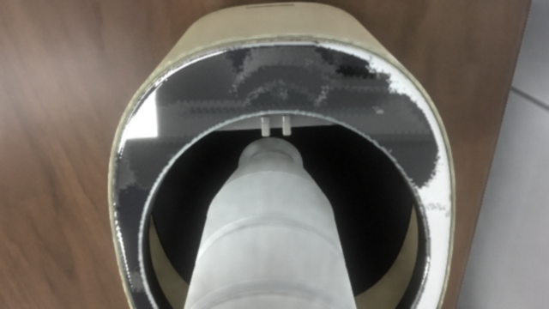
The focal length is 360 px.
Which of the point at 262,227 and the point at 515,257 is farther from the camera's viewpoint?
the point at 515,257

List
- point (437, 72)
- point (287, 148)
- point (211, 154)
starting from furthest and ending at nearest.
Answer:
1. point (211, 154)
2. point (437, 72)
3. point (287, 148)

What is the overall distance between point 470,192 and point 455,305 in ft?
0.448

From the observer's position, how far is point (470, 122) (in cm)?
26.6

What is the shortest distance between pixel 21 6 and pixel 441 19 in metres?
0.267

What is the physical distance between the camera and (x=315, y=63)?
0.115 metres

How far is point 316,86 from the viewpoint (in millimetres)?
117

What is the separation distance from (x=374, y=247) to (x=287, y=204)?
0.094m

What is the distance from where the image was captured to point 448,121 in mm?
265

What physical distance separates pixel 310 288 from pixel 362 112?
2.31 inches

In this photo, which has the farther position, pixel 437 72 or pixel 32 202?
pixel 32 202

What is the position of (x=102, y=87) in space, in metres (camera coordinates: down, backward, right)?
(-0.047, -0.253, -0.121)

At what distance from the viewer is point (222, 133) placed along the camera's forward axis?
0.266 metres

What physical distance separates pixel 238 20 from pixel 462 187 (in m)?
0.232

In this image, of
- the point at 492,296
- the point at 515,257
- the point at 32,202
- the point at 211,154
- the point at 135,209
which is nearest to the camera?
the point at 135,209

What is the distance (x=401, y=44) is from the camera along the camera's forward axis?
239 millimetres

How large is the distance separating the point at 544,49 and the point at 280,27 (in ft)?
0.971

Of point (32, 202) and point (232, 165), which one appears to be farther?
point (32, 202)

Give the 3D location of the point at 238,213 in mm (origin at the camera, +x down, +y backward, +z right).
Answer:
(19, -114, -11)

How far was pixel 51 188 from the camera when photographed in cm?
29.4

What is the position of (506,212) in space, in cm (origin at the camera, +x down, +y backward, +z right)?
(6.0, -37.3, 24.0)

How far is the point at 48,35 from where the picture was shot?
23.7cm

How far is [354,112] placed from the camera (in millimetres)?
118
